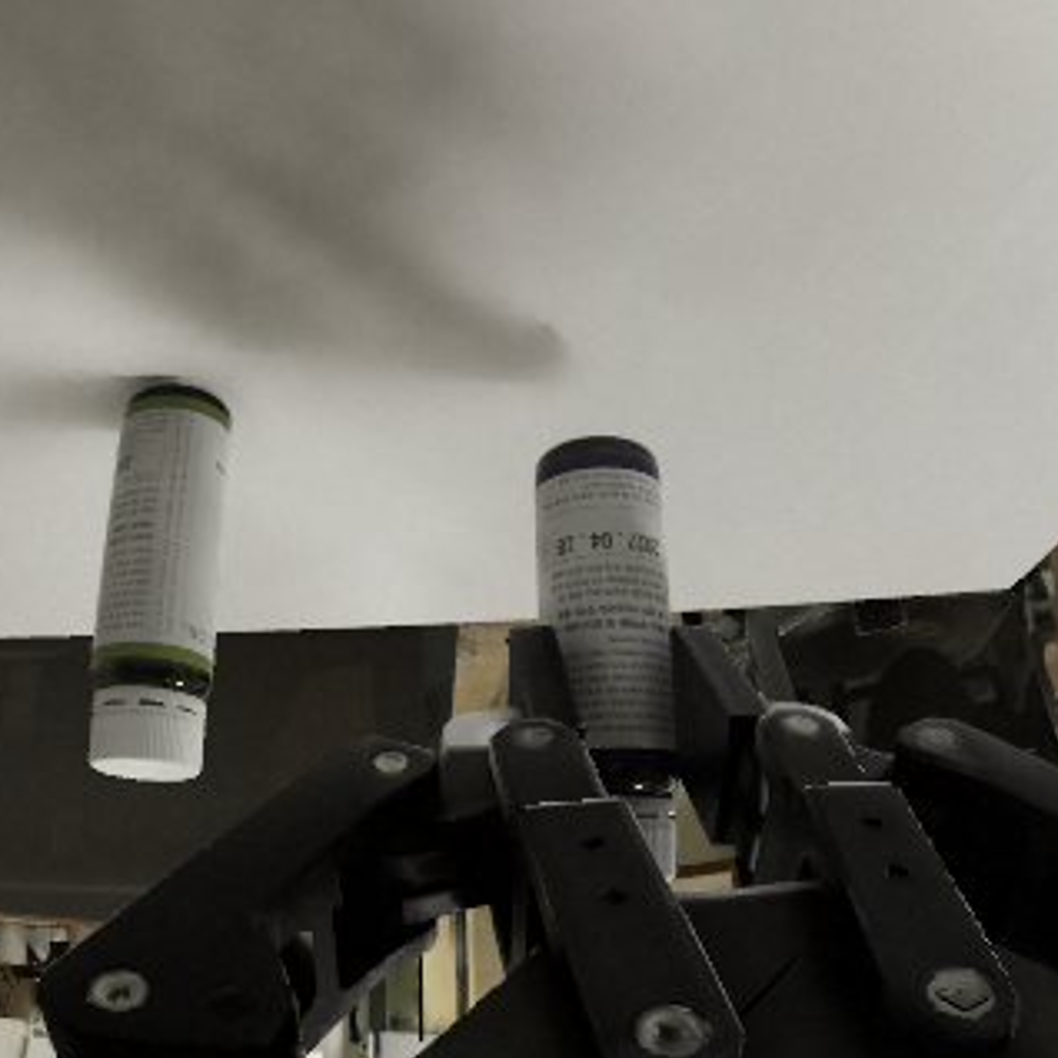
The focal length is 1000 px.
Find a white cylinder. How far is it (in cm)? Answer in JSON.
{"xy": [148, 547], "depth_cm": 18.3}
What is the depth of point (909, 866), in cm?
8.8
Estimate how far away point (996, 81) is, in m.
0.127
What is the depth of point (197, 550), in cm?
18.8
